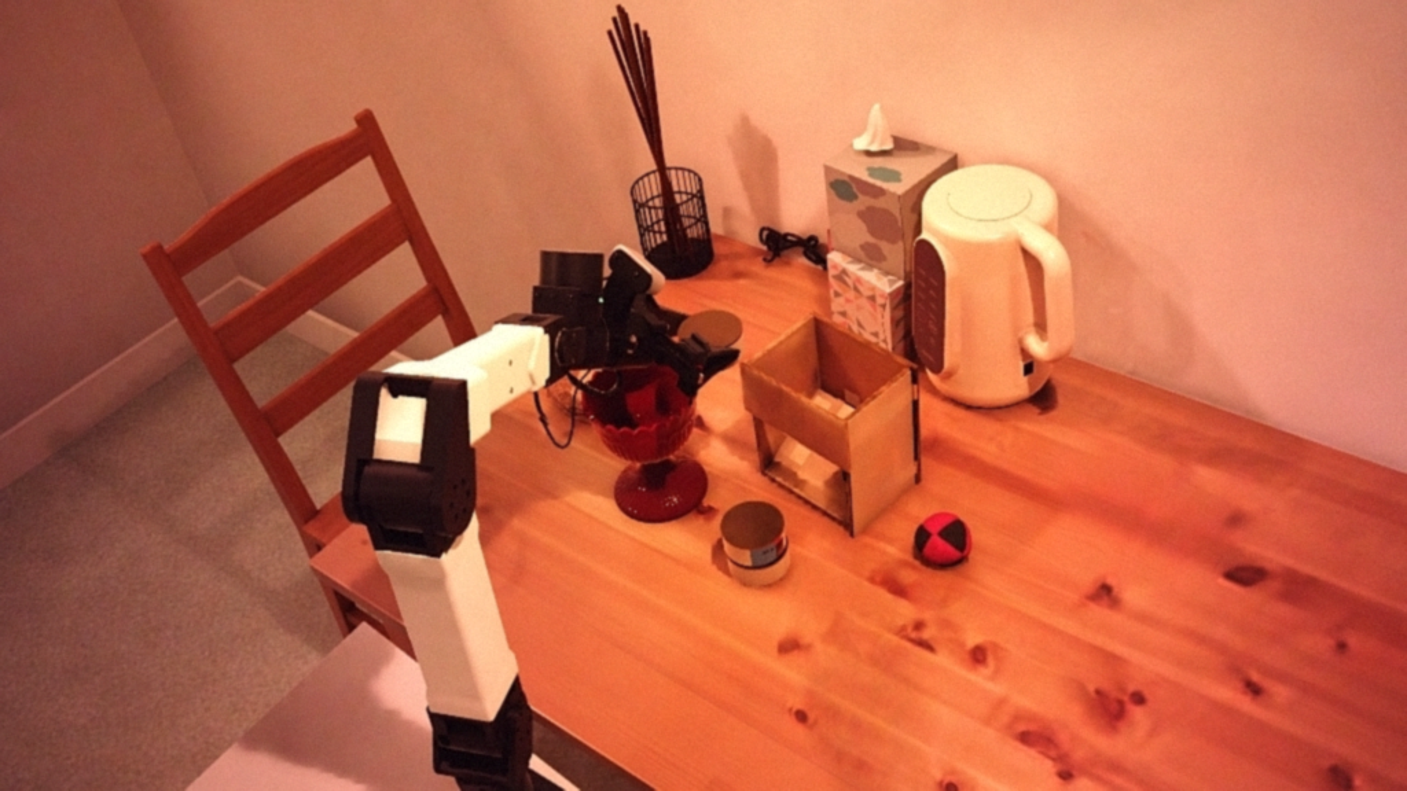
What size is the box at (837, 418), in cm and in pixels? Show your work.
Physical span ≈ 24.1 cm
Opposite edges: (751, 358), (921, 477)
Span in the image = sqrt((921 - 751)^2 + (477 - 358)^2) = 208 px
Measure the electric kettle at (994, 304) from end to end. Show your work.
Physical span ≈ 28.1 cm
Opposite edges: (994, 164), (994, 408)
Span in the image = 408 - 164 = 244 px
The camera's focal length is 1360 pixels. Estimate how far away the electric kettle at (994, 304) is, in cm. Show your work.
Depth = focal length * physical span / span in the image = 1360 * 28.1 / 244 = 156.6 cm
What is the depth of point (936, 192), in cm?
149.9
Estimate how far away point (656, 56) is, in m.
1.81
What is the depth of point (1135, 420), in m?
1.56
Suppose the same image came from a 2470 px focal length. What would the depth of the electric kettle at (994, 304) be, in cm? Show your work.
Depth = focal length * physical span / span in the image = 2470 * 28.1 / 244 = 284.5 cm
